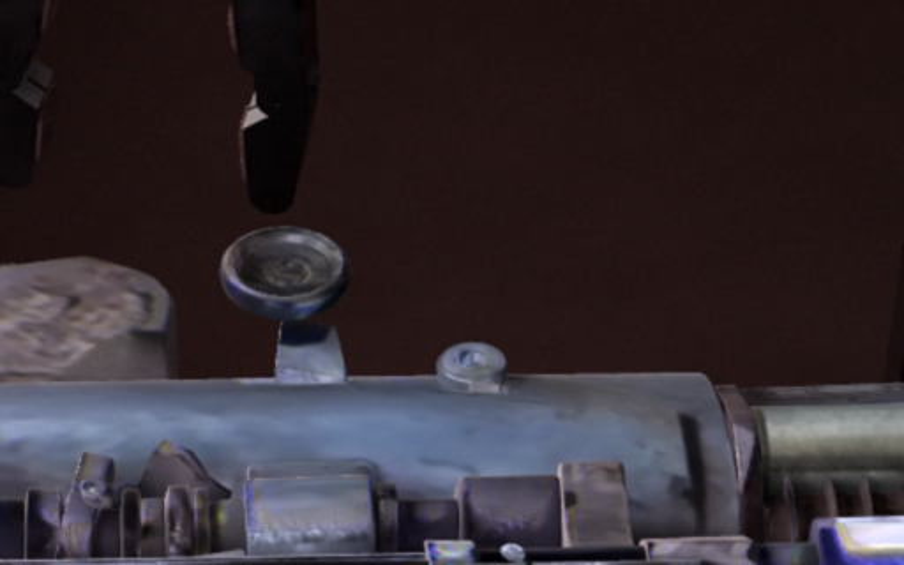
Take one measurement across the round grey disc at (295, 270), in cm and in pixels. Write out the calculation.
True size ≈ 5.0 cm
Endpoints: (222, 283), (349, 262)
Size in the image = √((349 − 222)² + (283 − 262)²) = 129 px
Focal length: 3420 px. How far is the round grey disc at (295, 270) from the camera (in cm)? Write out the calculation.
Distance = focal length × true size / size in the image = 3420 × 5.0 / 129 = 132.6 cm
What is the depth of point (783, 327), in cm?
301.6
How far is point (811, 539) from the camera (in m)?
1.12
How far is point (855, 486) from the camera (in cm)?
125.2
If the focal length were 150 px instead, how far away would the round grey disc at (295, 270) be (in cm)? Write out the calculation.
Distance = focal length × true size / size in the image = 150 × 5.0 / 129 = 5.8 cm
